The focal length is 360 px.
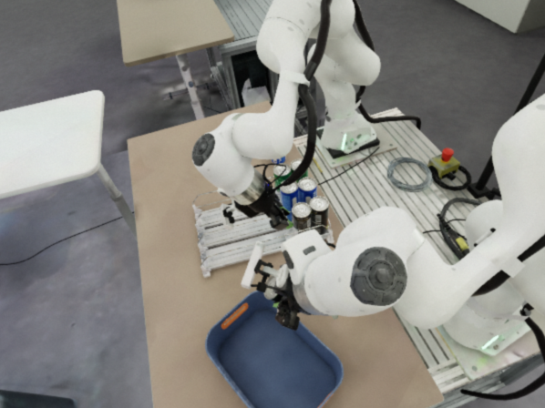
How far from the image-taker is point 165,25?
209.2cm

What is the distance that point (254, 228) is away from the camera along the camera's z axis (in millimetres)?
1072

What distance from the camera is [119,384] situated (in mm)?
1688

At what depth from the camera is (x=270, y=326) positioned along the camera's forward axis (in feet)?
2.89

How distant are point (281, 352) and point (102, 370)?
132.0cm

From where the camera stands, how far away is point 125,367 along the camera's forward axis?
1737 millimetres

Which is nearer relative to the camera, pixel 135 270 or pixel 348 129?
pixel 348 129

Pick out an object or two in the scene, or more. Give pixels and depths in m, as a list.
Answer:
- black beverage can [300,220]: 0.947 m

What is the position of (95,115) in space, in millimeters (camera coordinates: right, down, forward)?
(-762, -382, 1533)

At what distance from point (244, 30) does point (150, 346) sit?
6.604 ft

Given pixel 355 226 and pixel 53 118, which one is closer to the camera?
pixel 355 226

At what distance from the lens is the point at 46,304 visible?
2.00m

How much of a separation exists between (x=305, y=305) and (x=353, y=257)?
0.15m

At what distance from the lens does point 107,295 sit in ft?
6.56

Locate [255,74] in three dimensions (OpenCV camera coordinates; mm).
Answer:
(-114, -879, 2410)

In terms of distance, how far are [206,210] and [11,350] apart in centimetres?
153.2

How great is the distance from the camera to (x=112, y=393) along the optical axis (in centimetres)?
166.5
